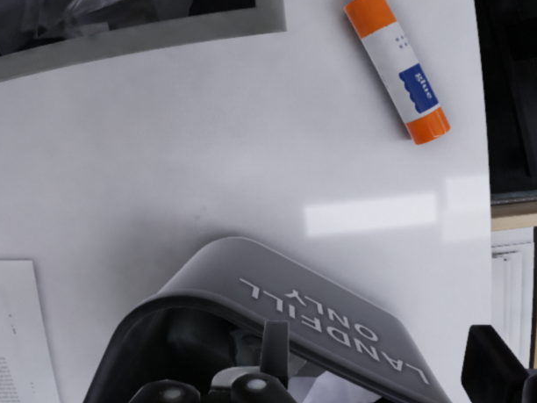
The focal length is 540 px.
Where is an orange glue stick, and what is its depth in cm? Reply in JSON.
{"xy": [421, 128], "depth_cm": 33.5}
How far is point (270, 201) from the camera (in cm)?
37.2
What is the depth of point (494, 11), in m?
1.062
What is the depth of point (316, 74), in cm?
35.1
